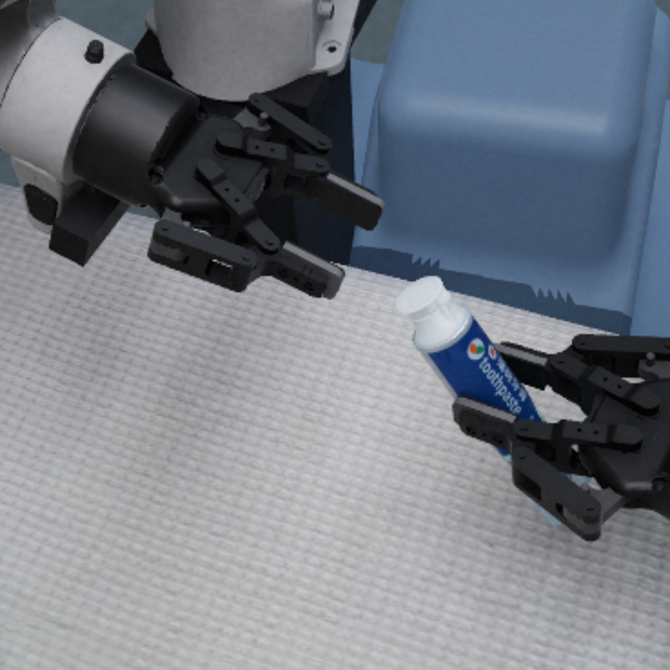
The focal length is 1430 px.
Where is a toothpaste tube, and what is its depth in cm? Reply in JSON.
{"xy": [465, 367], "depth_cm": 81.8}
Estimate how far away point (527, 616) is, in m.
0.898
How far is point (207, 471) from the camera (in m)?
0.994
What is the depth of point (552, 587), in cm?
90.8
